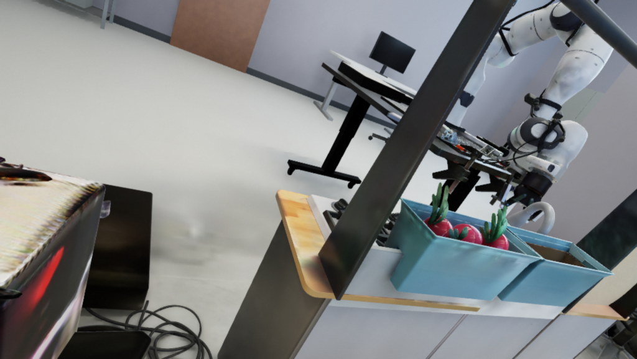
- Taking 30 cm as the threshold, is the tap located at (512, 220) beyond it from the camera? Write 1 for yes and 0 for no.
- 1
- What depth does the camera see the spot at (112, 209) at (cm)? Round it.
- That's 112 cm.
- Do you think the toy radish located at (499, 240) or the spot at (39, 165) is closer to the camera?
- Going with the toy radish located at (499, 240).
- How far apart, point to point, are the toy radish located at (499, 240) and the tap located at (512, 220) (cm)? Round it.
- My estimate is 32 cm.
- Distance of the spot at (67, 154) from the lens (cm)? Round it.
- The spot at (67, 154) sits about 142 cm away.
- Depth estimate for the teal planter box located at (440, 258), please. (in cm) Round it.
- About 49 cm from the camera.
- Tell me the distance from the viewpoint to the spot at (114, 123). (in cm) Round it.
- I'd say 180 cm.
